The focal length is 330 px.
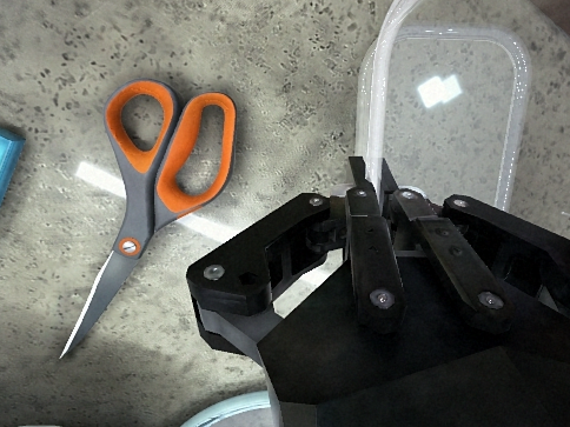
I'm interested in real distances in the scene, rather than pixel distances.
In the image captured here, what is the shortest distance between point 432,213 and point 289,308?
156mm

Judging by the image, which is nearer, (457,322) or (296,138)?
(457,322)

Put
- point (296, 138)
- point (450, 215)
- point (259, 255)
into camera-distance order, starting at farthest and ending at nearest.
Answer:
point (296, 138), point (450, 215), point (259, 255)

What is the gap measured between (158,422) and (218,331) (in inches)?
8.98

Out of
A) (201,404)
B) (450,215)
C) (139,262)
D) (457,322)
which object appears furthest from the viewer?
(201,404)

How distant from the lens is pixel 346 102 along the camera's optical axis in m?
0.199

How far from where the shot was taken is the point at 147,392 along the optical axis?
0.848 ft

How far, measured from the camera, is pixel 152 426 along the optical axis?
0.269 m

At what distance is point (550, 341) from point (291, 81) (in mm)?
172

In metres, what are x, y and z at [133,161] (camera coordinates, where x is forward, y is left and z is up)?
(0.189, 0.084, 0.030)

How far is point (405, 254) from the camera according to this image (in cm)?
10.1

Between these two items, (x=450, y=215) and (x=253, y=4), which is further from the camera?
(x=253, y=4)

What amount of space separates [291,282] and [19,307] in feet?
0.682

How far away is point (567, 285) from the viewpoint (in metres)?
0.084

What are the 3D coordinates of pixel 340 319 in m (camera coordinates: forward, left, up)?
(0.081, -0.014, -0.026)

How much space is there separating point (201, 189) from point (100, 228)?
6.8 cm

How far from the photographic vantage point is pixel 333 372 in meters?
0.071

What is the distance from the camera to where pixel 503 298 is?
0.075 meters

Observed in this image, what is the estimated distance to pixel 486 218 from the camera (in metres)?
0.110

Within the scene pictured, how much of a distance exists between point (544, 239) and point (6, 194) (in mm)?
269

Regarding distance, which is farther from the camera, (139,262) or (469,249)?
(139,262)

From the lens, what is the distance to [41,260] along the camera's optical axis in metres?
0.220

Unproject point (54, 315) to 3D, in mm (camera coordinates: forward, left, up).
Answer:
(233, 152, -67)
